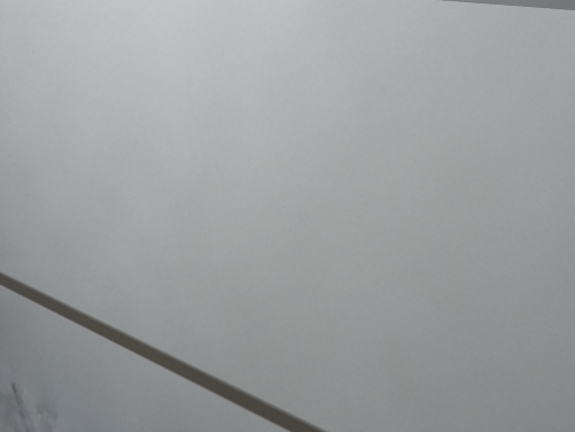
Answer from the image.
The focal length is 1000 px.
Q1. What distance is the spot at pixel (181, 13) from the camera at, in inches? Answer in JSON.
A1. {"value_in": 10.2}

Q2. Quick one: depth of the spot at pixel (305, 51), in inches? Answer in JSON.
A2. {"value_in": 9.0}

Q3. Camera-to-spot at pixel (418, 67) range, in inches? Answer in JSON.
A3. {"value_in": 8.1}

Q4. How much more depth does the spot at pixel (253, 201) have than the spot at pixel (447, 61), in inches? Answer in JSON.
A4. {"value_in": 2.0}

Q5. the depth at the spot at pixel (15, 253), in inches? Answer in JSON.
A5. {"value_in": 13.8}

Q6. The spot at pixel (490, 93) — depth, in inches? Answer in JSON.
A6. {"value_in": 7.6}

Q7. Measure how far the spot at pixel (447, 61) and the spot at pixel (253, 201) are from each other. Report lengths in inches. Answer in JSON.
A7. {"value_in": 2.8}

Q8. What distance separates the spot at pixel (181, 13) from the spot at pixel (15, 253), in inches? Answer in JSON.
A8. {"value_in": 5.2}

